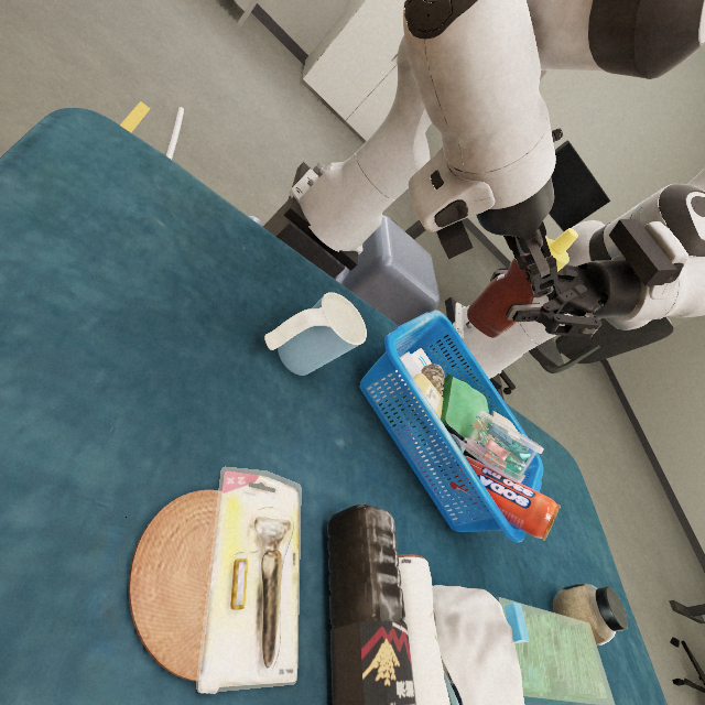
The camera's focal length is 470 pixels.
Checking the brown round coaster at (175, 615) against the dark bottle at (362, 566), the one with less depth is the brown round coaster.
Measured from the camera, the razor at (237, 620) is 16.7 in away.
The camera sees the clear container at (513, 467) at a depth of 26.1 in.
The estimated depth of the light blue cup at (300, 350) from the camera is 24.7 in.
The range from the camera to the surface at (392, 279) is 42.3 in.
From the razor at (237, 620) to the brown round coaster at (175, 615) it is 2.3 in.
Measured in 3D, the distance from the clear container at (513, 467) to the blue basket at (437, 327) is 12.2 in.
